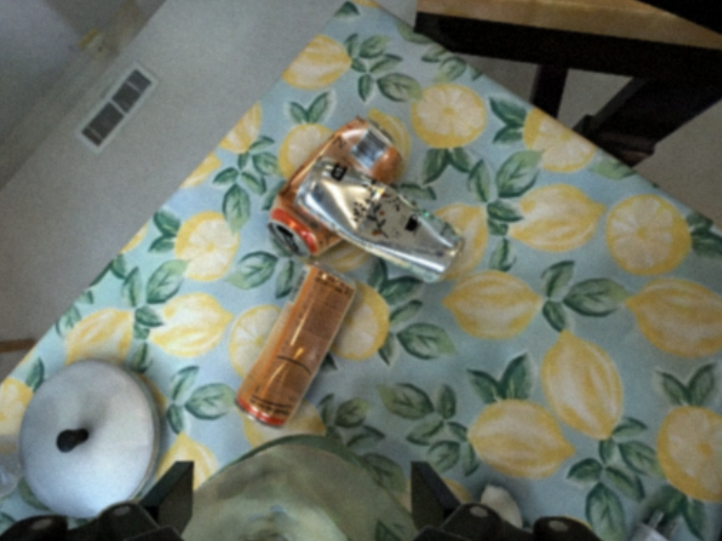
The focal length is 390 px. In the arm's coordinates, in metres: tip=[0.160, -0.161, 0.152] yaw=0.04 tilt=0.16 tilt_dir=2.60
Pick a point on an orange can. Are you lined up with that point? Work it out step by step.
Orange can: pixel (298, 330)
Where the gripper would land: (335, 396)
Gap right in the image ≈ -0.028 m
Gap up in the image ≈ 0.064 m
Image right, in the arm's axes = (cos(yaw), sin(yaw)) = (cos(0.04), sin(0.04)) = (0.999, 0.040)
Image up, in the arm's axes = (-sin(yaw), cos(yaw)) = (-0.040, 0.999)
Move = gap right × image right + gap up × image up = -0.028 × (0.999, 0.040) + 0.064 × (-0.040, 0.999) = (-0.031, 0.063) m
New position = tip + move = (0.160, -0.161) + (-0.031, 0.063) = (0.129, -0.098) m
Distance to move = √((-0.031)² + 0.063²) = 0.070 m
Lined up (within 0.02 m)? 0.070 ≥ 0.02, so no
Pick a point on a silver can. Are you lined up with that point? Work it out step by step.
Silver can: pixel (398, 241)
Where the gripper would land: (335, 396)
Gap right in the image ≈ 0.062 m
Gap up in the image ≈ 0.141 m
Image right, in the arm's axes = (cos(yaw), sin(yaw)) = (cos(0.04), sin(0.04)) = (0.999, 0.040)
Image up, in the arm's axes = (-sin(yaw), cos(yaw)) = (-0.040, 0.999)
Move = gap right × image right + gap up × image up = 0.062 × (0.999, 0.040) + 0.141 × (-0.040, 0.999) = (0.056, 0.143) m
New position = tip + move = (0.160, -0.161) + (0.056, 0.143) = (0.216, -0.018) m
Distance to move = √(0.056² + 0.143²) = 0.154 m
Lined up (within 0.02 m)? 0.154 ≥ 0.02, so no
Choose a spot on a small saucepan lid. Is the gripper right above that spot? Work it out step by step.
Small saucepan lid: pixel (109, 457)
Where the gripper would land: (335, 396)
Gap right in the image ≈ -0.222 m
Gap up in the image ≈ -0.057 m
Image right, in the arm's axes = (cos(yaw), sin(yaw)) = (cos(0.04), sin(0.04)) = (0.999, 0.040)
Image up, in the arm's axes = (-sin(yaw), cos(yaw)) = (-0.040, 0.999)
Move = gap right × image right + gap up × image up = -0.222 × (0.999, 0.040) + (-0.057) × (-0.040, 0.999) = (-0.219, -0.066) m
New position = tip + move = (0.160, -0.161) + (-0.219, -0.066) = (-0.059, -0.227) m
Distance to move = √((-0.219)² + (-0.066)²) = 0.229 m
Lined up (within 0.02 m)? 0.229 ≥ 0.02, so no
